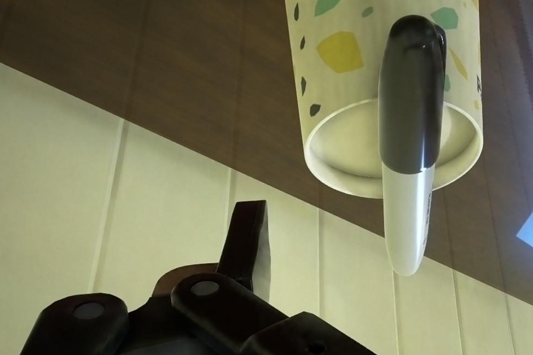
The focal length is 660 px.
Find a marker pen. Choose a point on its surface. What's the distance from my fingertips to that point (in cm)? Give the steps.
Where the fingertips would meet: at (437, 213), depth: about 17.2 cm
Marker pen: at (410, 193), depth: about 20.9 cm
Forward = object depth - fingertip depth = 20.9 - 17.2 = 3.7 cm
Right of the fingertips: about -0.2 cm
Down from the fingertips: about -0.5 cm
Distance = sqrt(forward^2 + right^2 + down^2) = sqrt(3.7^2 + (-0.2)^2 + (-0.5)^2) = 3.7 cm
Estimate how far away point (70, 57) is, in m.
0.34
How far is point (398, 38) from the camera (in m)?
0.16
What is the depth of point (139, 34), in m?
0.33
